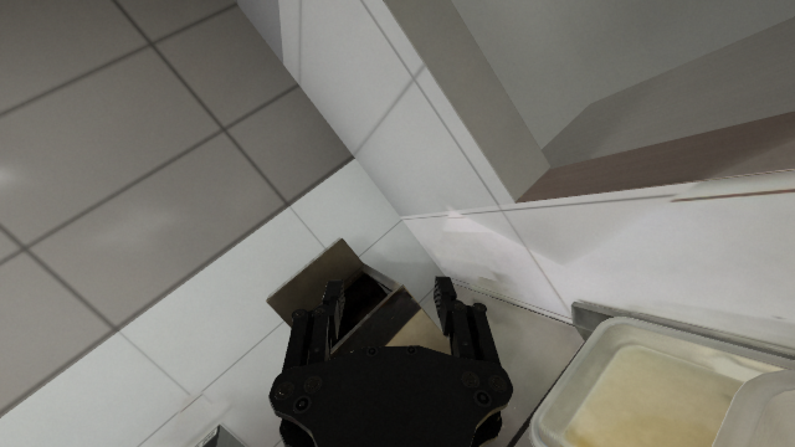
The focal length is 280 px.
To land the fingertips on the spot at pixel (677, 411), translate the gripper 36.2 centimetres right, 26.0 centimetres down and 5.4 centimetres forward.
For a straight-on approach to the spot at pixel (697, 422), shift the end effector 36.6 centimetres right and 25.2 centimetres down.
Distance from the fingertips to the spot at pixel (422, 324): 44.0 centimetres.
The approach-axis offset between the TCP and the spot at pixel (697, 422) is 3.7 centimetres.
